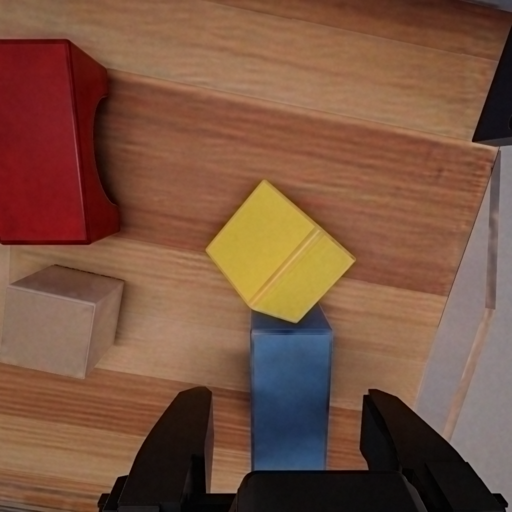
> Find the gripper displacement, left-right and up-down in the camera view, that aligns it with the spot at pixel 203,10. (Unit: cm) Round it. Say it as you would aloud.
three centimetres left, then fourteen centimetres up
> how far left right up down to get on the spot at pixel 417,154
(Unit: cm) Round it. Say it as you would aloud.
five centimetres right, then nine centimetres up
> In the gripper's own coordinates, how far up or down is the spot at pixel 210,18 from its approach axis? (Unit: cm) Round it. Say it as you would aloud.
fourteen centimetres up
> Along the approach direction, how far must the gripper still advance to reach the spot at pixel 203,10? (Unit: cm) Round it. Say it as you would aloud.
three centimetres
> Left or right: where is the spot at pixel 210,18 relative to the jaws?
left
